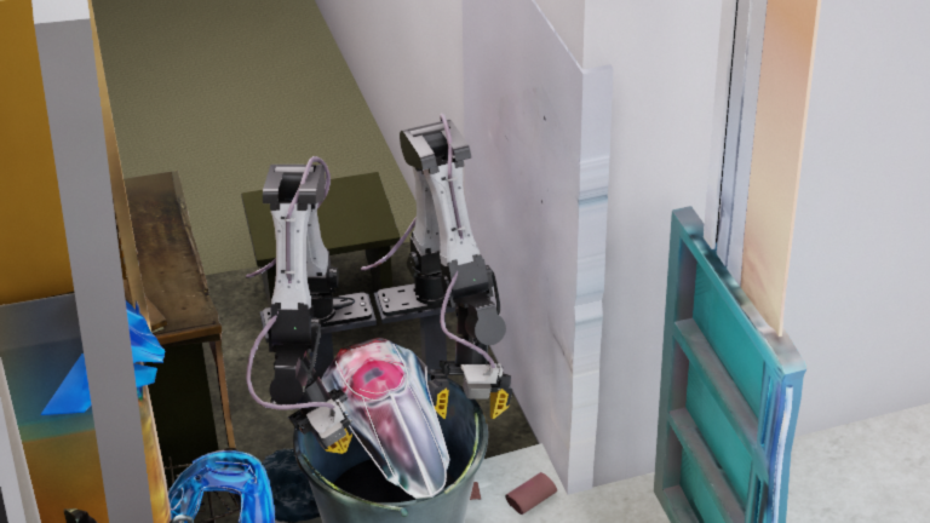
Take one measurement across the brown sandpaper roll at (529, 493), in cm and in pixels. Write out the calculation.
Physical size ≈ 8.7 cm
Edge pixels: (512, 506), (550, 480)
Size in the image = √((550 − 512)² + (506 − 480)²) = 46 px
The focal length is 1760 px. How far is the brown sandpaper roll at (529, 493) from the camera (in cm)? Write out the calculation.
Distance = focal length × physical size ÷ size in the image = 1760 × 8.7 ÷ 46 = 332.9 cm
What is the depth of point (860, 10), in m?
2.807
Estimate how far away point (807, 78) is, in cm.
233.2
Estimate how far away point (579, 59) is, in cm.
271.1
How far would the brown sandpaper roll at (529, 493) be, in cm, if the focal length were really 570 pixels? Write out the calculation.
Distance = focal length × physical size ÷ size in the image = 570 × 8.7 ÷ 46 = 107.8 cm
